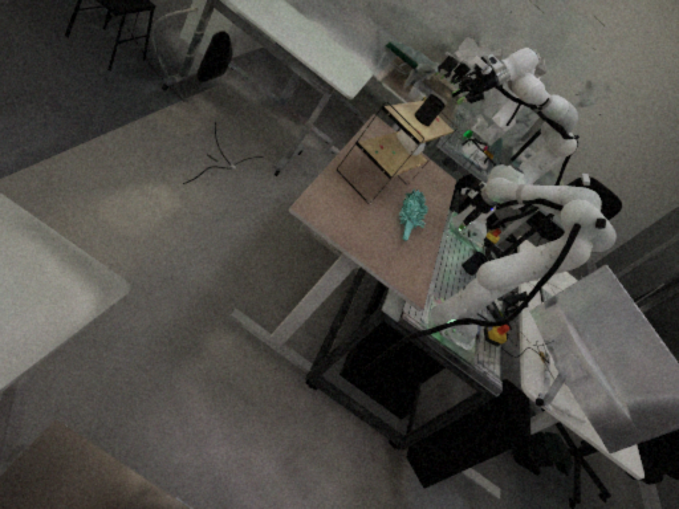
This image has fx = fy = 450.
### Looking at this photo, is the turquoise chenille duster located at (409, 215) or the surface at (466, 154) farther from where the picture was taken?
The surface at (466, 154)

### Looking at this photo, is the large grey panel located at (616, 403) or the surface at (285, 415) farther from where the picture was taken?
The surface at (285, 415)

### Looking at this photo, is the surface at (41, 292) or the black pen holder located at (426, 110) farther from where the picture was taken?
The black pen holder located at (426, 110)

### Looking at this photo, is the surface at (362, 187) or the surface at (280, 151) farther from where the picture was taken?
The surface at (280, 151)

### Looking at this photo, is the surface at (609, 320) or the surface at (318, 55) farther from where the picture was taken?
The surface at (318, 55)

